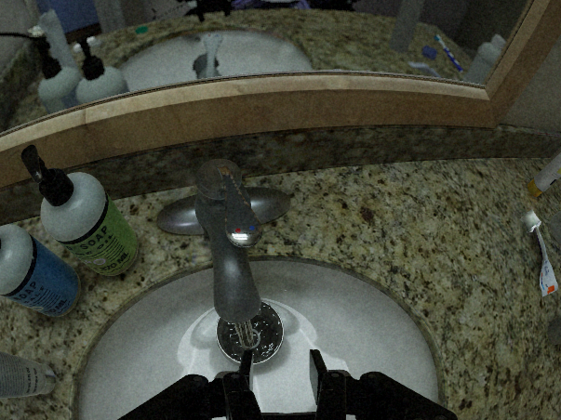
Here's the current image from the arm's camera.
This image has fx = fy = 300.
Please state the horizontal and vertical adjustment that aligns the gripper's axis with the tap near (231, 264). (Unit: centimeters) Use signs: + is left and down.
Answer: (3.9, -5.9)
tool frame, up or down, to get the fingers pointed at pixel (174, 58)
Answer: up
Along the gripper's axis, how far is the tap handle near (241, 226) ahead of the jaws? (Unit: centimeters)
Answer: 2.9
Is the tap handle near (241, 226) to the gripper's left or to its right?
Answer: left
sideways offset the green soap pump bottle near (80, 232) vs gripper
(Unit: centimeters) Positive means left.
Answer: 16.7
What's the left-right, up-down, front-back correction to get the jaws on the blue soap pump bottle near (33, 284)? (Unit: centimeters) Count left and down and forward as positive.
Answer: (22.5, -3.8, 2.9)
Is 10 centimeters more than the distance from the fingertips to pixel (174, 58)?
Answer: no
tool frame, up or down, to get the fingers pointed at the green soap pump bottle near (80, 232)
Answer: up
